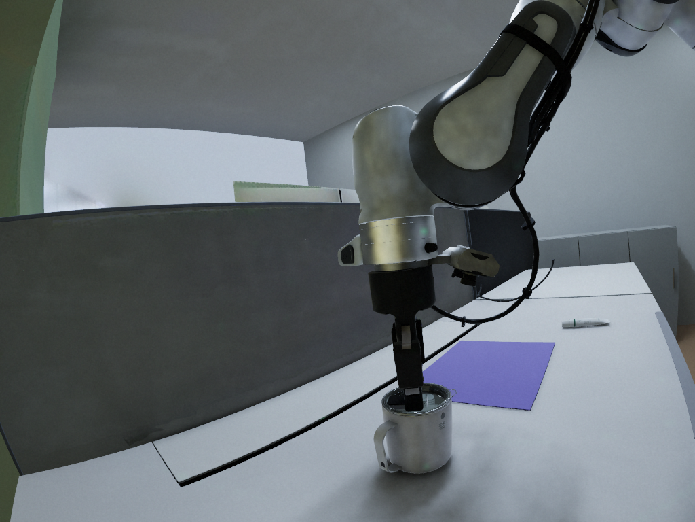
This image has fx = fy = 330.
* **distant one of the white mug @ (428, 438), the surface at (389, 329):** The surface at (389, 329).
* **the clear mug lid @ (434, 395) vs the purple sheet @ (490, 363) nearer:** The clear mug lid.
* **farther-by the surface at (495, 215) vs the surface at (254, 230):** 0.964 m.
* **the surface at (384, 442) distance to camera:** 0.437 m.
